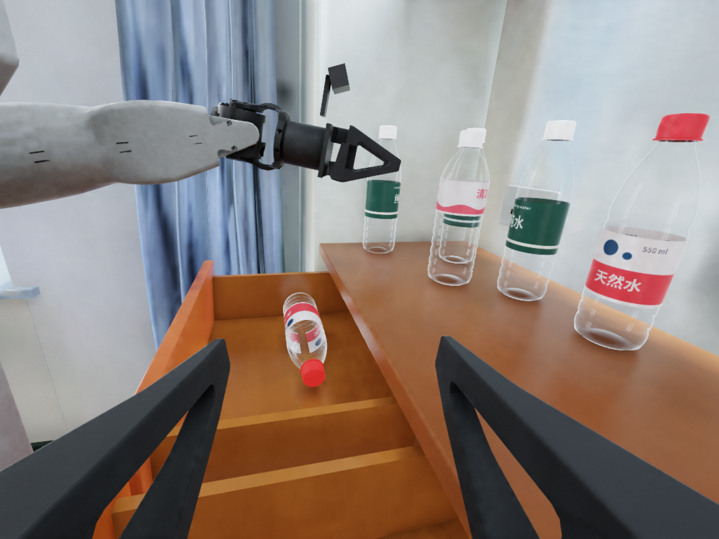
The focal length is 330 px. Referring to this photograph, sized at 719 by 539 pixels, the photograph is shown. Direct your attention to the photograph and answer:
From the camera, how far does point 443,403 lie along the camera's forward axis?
0.108m

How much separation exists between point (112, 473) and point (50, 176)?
41.7cm

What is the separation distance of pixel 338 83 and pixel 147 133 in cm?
23.3

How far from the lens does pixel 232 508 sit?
231 millimetres

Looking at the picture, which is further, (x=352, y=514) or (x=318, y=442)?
(x=318, y=442)

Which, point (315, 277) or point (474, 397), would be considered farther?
point (315, 277)

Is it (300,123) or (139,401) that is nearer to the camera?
(139,401)

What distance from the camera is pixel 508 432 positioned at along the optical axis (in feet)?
0.233

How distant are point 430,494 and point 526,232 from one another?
317mm

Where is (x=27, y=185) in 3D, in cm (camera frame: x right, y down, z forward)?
(-34.9, -8.8, 32.6)

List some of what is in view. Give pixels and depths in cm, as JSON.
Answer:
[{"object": "red cap water bottle", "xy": [612, 313], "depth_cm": 33.4}, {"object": "green label water bottle", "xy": [544, 234], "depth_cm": 41.5}, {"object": "clear water bottle", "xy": [463, 207], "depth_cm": 44.4}]

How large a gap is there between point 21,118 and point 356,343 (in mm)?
509

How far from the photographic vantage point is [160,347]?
336 mm

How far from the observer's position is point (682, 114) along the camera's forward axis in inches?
11.29

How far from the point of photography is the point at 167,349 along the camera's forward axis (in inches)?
13.18

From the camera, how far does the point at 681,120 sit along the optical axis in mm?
287

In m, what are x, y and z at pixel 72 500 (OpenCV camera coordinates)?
(-0.044, 0.035, 0.048)

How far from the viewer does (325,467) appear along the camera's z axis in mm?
249
